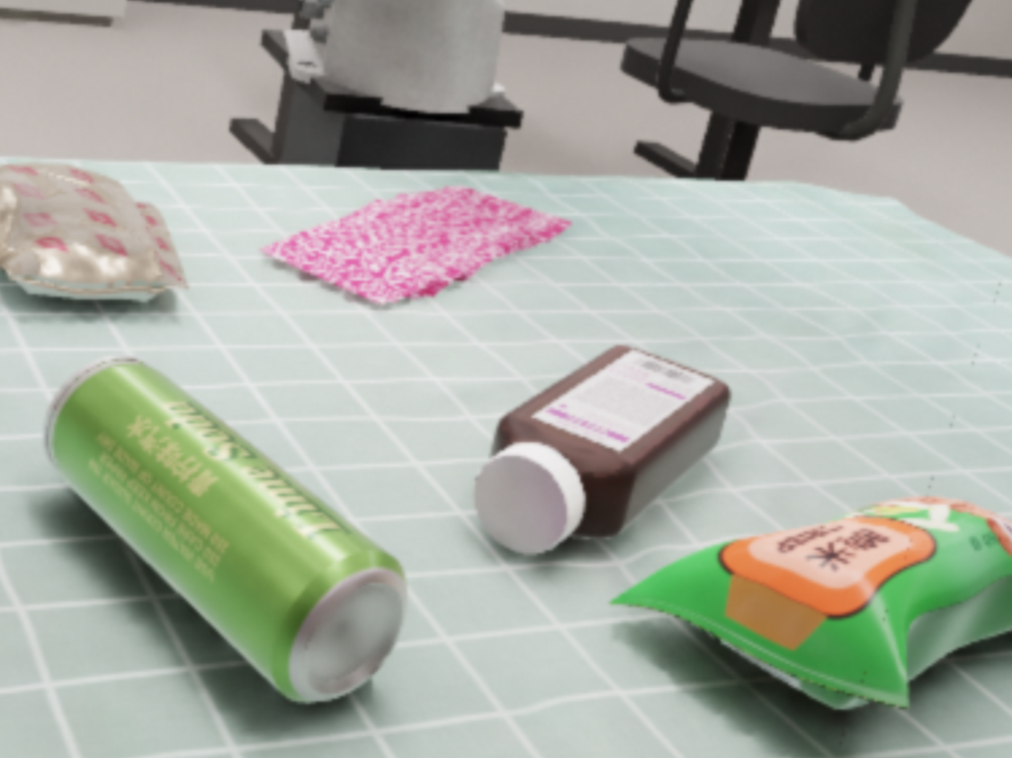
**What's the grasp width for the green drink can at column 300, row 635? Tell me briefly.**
About 5.3 centimeters.

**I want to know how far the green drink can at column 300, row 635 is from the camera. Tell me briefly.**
Around 44.8 centimeters.

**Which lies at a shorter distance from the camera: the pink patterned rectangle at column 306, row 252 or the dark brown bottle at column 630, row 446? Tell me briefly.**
The dark brown bottle is nearer.

